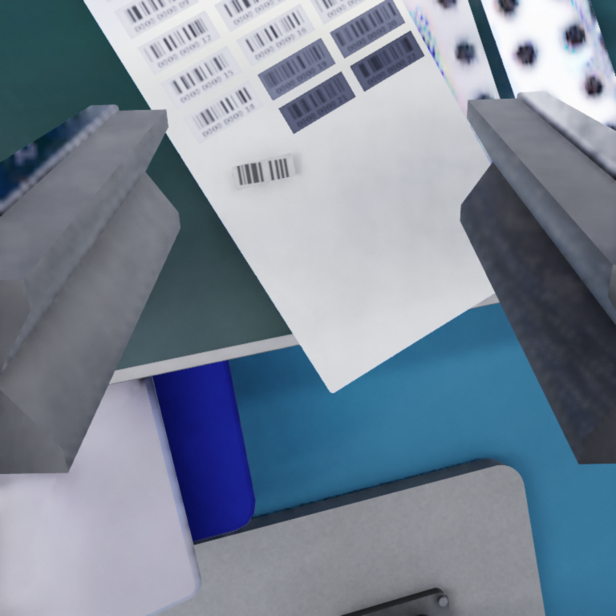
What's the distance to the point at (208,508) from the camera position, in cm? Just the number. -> 57
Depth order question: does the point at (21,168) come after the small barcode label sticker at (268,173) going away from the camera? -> no
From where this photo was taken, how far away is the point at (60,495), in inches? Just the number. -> 19
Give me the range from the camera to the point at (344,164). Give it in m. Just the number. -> 0.22
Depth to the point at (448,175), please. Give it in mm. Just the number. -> 225
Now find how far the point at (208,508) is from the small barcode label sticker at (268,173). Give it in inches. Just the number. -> 16
